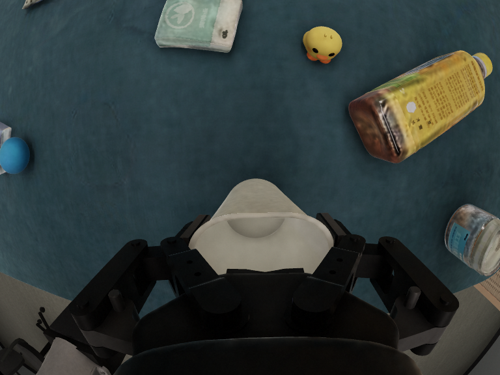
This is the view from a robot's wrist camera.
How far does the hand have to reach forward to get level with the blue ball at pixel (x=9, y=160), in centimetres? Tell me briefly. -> 2.4 cm from the fingertips.
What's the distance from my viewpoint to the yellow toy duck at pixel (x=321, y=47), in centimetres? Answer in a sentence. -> It's about 16.4 cm away.
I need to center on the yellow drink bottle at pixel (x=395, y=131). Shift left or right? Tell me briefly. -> Easy: right.
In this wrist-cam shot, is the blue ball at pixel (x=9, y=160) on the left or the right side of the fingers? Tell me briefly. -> Left, no doubt.
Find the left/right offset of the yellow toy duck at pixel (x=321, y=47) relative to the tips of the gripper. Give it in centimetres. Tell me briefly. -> Close to 4.9 cm right.
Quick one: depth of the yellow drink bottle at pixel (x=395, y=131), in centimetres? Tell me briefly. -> About 14.7 cm.
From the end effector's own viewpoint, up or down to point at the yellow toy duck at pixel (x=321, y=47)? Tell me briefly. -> Up.
